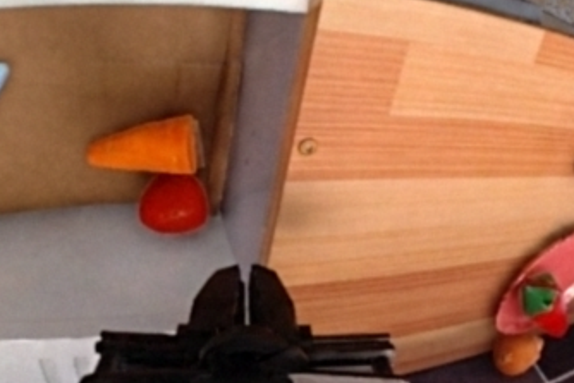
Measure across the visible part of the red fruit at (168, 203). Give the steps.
Real size ≈ 3.8 cm
Opposite edges: (139, 203), (207, 203)
Size in pixels = 207 - 139 = 68 px
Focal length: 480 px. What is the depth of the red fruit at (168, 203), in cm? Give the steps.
Depth = focal length · real size / size in pixels = 480 · 3.8 / 68 = 26.8 cm
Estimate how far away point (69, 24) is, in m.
0.204
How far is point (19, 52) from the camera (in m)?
0.202
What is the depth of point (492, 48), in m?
0.172
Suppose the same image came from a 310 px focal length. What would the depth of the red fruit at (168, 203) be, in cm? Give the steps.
Depth = focal length · real size / size in pixels = 310 · 3.8 / 68 = 17.3 cm
